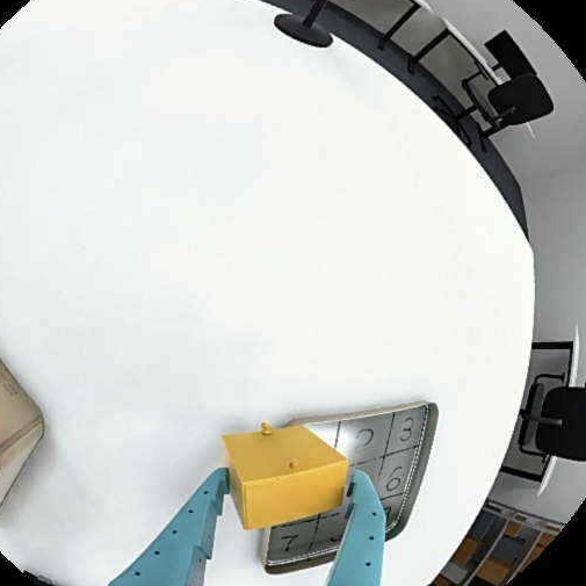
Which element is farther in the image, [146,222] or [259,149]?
[259,149]

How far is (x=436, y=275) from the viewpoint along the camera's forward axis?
255mm

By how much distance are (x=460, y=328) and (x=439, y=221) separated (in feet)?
0.430

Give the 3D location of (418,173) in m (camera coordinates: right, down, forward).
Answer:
(0.154, -0.143, 0.267)

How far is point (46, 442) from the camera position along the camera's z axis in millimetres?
97

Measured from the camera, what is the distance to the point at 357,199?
0.715 feet

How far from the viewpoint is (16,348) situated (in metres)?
0.097

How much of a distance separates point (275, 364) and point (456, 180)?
36.6 cm

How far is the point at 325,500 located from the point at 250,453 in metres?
0.035

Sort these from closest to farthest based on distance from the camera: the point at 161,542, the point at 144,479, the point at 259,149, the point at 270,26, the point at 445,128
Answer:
the point at 161,542, the point at 144,479, the point at 259,149, the point at 270,26, the point at 445,128

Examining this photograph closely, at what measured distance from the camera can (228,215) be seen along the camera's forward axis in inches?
6.63

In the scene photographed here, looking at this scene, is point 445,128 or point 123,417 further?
point 445,128

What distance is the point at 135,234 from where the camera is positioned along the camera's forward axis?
0.464 ft

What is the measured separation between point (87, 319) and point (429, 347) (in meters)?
0.295

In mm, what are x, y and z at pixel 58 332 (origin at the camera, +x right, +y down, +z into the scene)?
(-146, 26, 114)

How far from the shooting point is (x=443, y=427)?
0.813ft

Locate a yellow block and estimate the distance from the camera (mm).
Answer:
[269, 492], 67 mm

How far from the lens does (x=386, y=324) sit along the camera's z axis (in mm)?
216
